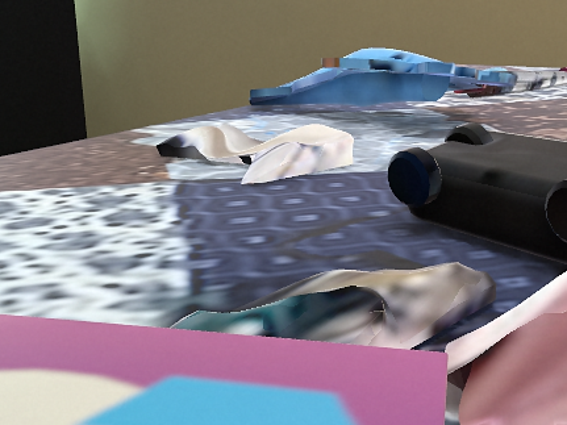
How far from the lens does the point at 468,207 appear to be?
0.276 metres

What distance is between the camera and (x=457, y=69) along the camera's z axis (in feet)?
1.599

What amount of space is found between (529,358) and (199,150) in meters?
0.288

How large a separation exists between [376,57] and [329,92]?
0.165ft

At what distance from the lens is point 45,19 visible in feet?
5.164

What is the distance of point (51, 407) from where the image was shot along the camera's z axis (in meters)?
0.123

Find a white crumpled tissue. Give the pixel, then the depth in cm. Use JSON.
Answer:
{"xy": [322, 142], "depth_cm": 39.4}

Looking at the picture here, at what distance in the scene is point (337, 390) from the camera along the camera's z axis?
12.9 centimetres

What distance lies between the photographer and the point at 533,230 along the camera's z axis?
0.256m

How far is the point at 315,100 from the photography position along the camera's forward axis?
57.8 centimetres

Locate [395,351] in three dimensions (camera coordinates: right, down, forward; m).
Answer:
(0.021, 0.026, 0.143)

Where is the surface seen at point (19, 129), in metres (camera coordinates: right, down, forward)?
(-0.600, -0.188, 1.716)

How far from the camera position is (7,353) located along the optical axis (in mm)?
143

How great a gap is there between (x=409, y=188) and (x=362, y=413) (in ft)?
0.557

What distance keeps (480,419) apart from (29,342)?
0.088 meters

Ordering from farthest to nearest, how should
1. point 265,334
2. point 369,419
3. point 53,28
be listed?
point 53,28, point 265,334, point 369,419

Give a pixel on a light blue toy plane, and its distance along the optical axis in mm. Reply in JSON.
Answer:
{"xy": [351, 78], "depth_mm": 535}

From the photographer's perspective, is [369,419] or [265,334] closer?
[369,419]
